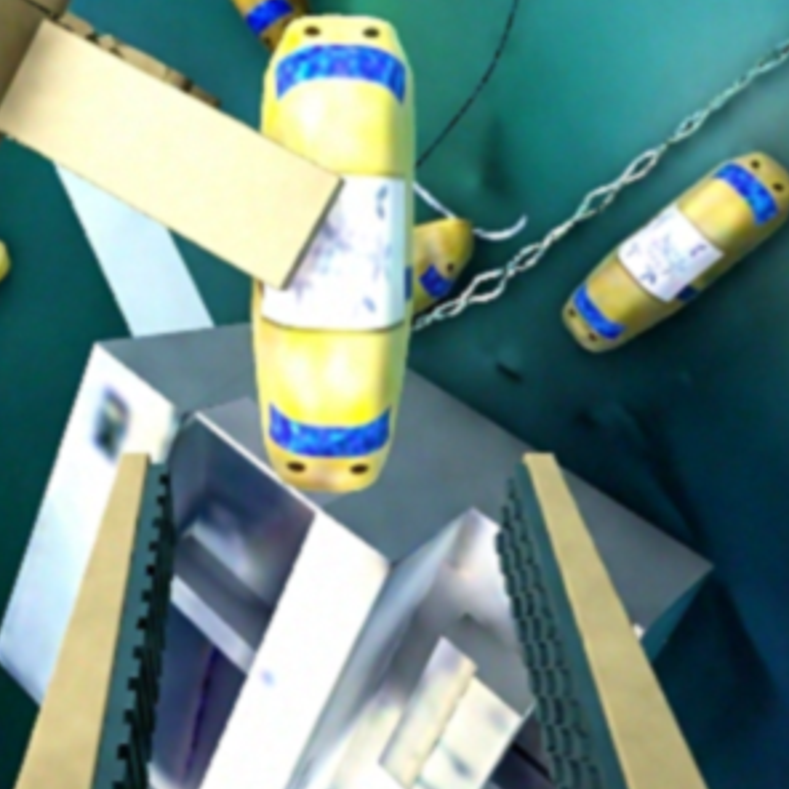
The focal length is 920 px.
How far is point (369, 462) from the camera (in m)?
0.171
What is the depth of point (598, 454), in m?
0.360
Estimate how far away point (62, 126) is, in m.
0.155
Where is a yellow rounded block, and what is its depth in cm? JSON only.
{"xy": [313, 107], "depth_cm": 15.6}
